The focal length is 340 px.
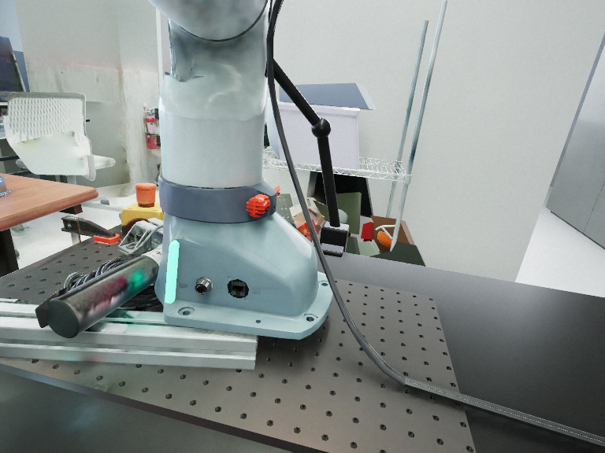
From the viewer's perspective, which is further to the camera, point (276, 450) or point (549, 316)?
point (549, 316)

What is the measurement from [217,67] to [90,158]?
2053 millimetres

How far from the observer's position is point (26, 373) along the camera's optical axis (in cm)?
34.2

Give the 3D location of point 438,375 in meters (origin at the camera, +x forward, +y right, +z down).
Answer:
(0.384, 0.154, 0.169)

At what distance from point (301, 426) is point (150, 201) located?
0.52 m

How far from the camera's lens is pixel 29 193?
724 millimetres

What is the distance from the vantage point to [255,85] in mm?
358

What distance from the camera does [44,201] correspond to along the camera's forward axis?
0.69 metres

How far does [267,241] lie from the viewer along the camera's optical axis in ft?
1.18

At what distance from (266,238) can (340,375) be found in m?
0.17

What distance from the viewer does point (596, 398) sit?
38.9 cm

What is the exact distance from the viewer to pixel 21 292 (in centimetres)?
46.0

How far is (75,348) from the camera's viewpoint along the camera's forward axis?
352 mm

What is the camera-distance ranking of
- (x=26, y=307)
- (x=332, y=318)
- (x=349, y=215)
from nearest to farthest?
(x=26, y=307), (x=332, y=318), (x=349, y=215)

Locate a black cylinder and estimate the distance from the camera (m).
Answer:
(87, 298), 0.330 m

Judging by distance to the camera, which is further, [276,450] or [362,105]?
[362,105]

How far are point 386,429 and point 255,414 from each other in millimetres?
122

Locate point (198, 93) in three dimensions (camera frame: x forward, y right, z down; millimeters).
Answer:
(319, -98, -125)
